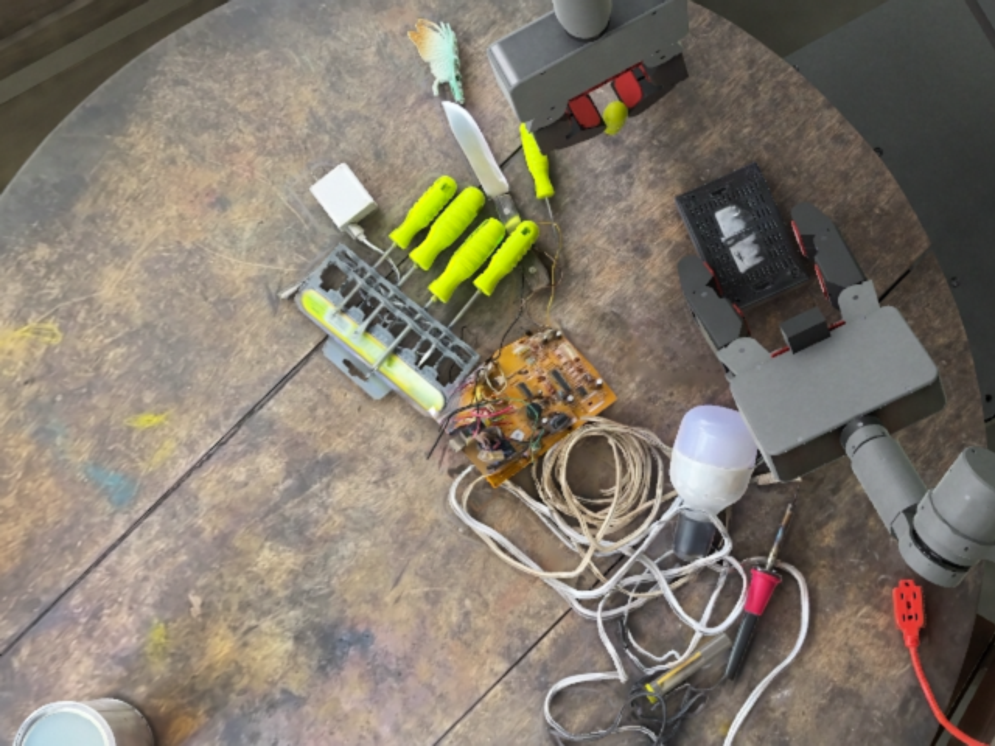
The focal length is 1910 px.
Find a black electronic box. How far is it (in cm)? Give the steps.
Position in the image: (729, 204)
Edge pixels: (714, 180), (769, 299)
Size in the image = sqrt((769 - 714)**2 + (299 - 180)**2) = 131 px
Physical size ~ 13.9 cm
Distance from the camera = focal length * physical size / size in the image = 1910 * 13.9 / 131 = 202.7 cm
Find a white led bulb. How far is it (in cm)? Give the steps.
Position in the image: (712, 462)
Edge pixels: (696, 508), (729, 408)
Size in the image = sqrt((729 - 696)**2 + (508 - 408)**2) = 105 px
Physical size ~ 10.5 cm
Distance from the camera = focal length * physical size / size in the image = 1910 * 10.5 / 105 = 191.0 cm
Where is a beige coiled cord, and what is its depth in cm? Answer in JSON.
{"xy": [633, 443], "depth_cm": 195.7}
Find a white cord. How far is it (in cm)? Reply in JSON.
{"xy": [568, 589], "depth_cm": 195.2}
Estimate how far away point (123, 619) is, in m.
1.984
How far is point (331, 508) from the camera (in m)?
1.988
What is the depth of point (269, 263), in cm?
203.7
